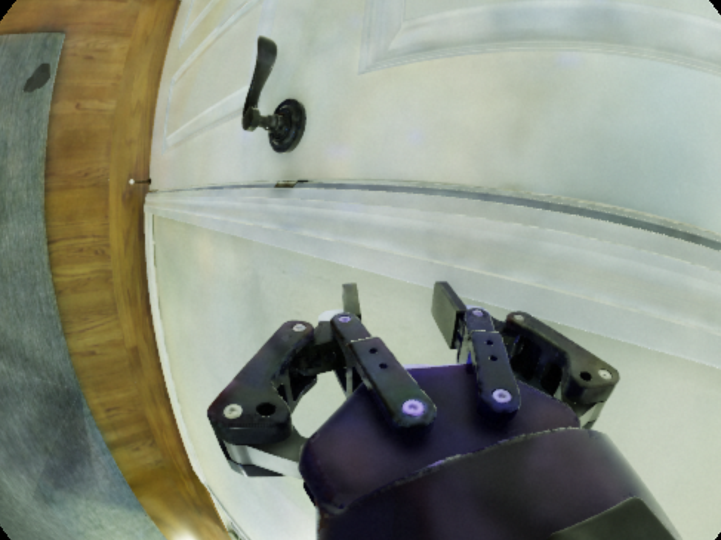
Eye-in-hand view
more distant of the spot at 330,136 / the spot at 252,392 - the spot at 330,136
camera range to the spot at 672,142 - 0.097 m
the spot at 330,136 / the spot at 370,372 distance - 0.245 m
